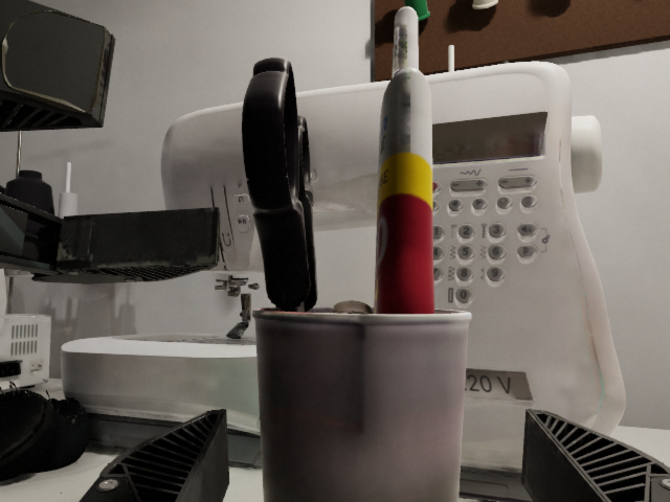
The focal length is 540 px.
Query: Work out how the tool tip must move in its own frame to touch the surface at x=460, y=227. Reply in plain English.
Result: The TCP reaches the surface at x=460, y=227 after a tool-frame translation of 8.0 cm right, 5.8 cm up and 18.4 cm forward.
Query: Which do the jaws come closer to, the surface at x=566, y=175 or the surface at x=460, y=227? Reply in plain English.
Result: Comparing distances from the fingertips to the surface at x=566, y=175 and to the surface at x=460, y=227, the shorter one belongs to the surface at x=460, y=227.
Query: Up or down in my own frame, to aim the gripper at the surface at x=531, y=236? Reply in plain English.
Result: In gripper coordinates, the vertical direction toward the surface at x=531, y=236 is up.
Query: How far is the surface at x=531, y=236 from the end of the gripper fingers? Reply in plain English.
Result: The distance separating the surface at x=531, y=236 from the fingertips is 21.3 cm.
